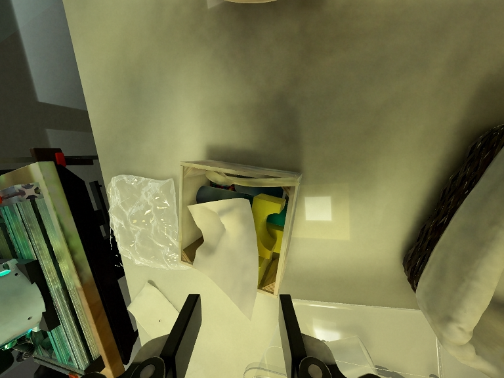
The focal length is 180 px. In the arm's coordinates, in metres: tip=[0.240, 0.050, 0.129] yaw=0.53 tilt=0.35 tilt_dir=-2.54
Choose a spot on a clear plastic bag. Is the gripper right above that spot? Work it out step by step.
Clear plastic bag: at (152, 242)
Spot straight below the gripper: (275, 236)
Error right in the picture: about -0.203 m
Error up in the picture: about -0.046 m
Picture right, in the arm's axes = (cos(yaw), sin(yaw)) = (cos(0.53), sin(0.53)) = (0.863, 0.506)
Picture up, in the arm's axes = (-sin(yaw), cos(yaw)) = (-0.506, 0.863)
Move = error right * picture right + error up * picture up = -0.203 * (0.863, 0.506) + (-0.046) * (-0.506, 0.863) = (-0.152, -0.142) m
Goal = tip + move = (0.240, 0.050) + (-0.152, -0.142) = (0.088, -0.092) m
Length of the move = sqrt((-0.152)^2 + (-0.142)^2) = 0.208 m
Lined up (within 0.02 m)? 0.208 >= 0.02, so no
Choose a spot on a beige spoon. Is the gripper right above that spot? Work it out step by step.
Beige spoon: at (278, 182)
Spot straight below the gripper: (275, 236)
Error right in the picture: about 0.010 m
Error up in the picture: about 0.072 m
Picture right, in the arm's axes = (cos(yaw), sin(yaw)) = (cos(0.53), sin(0.53)) = (0.863, 0.506)
Picture up, in the arm's axes = (-sin(yaw), cos(yaw)) = (-0.506, 0.863)
Move = error right * picture right + error up * picture up = 0.010 * (0.863, 0.506) + 0.072 * (-0.506, 0.863) = (-0.028, 0.067) m
Goal = tip + move = (0.240, 0.050) + (-0.028, 0.067) = (0.212, 0.117) m
Length of the move = sqrt((-0.028)^2 + 0.067^2) = 0.073 m
Lined up (within 0.02 m)? 0.073 >= 0.02, so no
